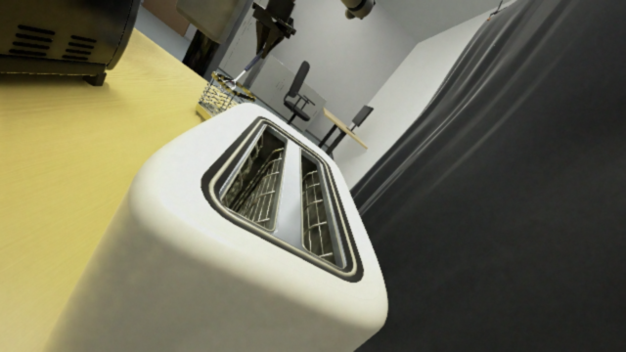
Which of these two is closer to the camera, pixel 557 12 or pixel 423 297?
pixel 423 297

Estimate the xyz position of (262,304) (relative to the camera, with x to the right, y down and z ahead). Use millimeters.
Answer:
(-16, 42, 71)

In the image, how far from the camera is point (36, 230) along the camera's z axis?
17.1 centimetres

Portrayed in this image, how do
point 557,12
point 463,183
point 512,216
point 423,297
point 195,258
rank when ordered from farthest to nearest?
1. point 557,12
2. point 463,183
3. point 423,297
4. point 512,216
5. point 195,258

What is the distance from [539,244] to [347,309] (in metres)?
0.528

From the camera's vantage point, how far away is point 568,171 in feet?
1.587

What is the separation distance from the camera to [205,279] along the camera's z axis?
64 millimetres

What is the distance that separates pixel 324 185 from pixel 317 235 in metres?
0.046

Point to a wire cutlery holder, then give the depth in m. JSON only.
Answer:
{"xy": [201, 108], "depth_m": 0.500}

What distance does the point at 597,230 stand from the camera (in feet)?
1.108

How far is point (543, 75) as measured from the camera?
761mm

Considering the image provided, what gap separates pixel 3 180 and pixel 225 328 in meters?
0.259

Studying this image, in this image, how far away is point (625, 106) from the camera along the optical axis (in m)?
0.484

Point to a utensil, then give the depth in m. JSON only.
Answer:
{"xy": [256, 60], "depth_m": 0.560}

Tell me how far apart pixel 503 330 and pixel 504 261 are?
0.534ft

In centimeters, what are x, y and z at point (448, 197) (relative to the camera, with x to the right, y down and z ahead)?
(48.9, 7.6, 78.2)

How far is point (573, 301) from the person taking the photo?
28.3 cm

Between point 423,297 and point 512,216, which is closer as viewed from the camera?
point 512,216

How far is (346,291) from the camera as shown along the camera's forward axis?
0.085m
